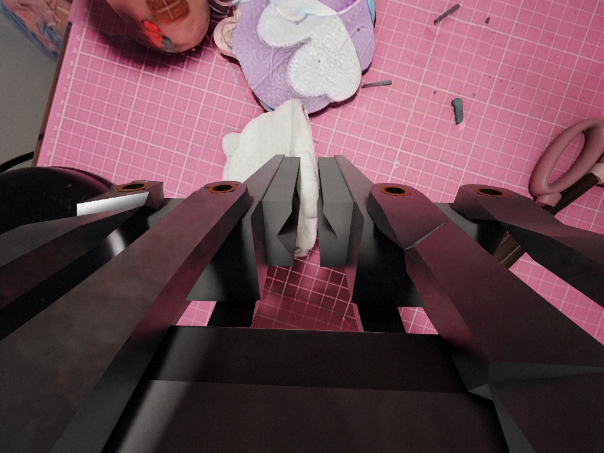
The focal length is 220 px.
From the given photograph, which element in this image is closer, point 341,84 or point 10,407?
point 10,407

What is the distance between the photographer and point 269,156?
0.489ft

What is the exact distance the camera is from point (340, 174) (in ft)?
0.253

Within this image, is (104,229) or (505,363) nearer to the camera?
(505,363)

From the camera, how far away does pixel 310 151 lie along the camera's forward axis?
0.366ft

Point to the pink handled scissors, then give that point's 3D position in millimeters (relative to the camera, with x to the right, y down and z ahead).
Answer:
[589,125], at (193, -68, 146)

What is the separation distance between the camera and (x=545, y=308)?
0.062 ft

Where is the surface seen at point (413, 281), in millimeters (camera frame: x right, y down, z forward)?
(14, 7, 27)

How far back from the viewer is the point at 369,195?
0.148ft

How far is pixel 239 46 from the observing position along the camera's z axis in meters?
0.141

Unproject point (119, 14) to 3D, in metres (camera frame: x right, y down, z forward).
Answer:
(-0.112, -0.130, 0.133)

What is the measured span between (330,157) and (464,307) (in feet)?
0.300

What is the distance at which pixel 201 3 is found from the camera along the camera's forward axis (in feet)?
0.463

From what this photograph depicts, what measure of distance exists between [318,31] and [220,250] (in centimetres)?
16.8

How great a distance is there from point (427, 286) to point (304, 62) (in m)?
0.167

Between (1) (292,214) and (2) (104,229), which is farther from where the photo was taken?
(1) (292,214)

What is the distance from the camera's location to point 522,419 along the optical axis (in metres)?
0.013

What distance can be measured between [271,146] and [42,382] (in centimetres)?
14.9
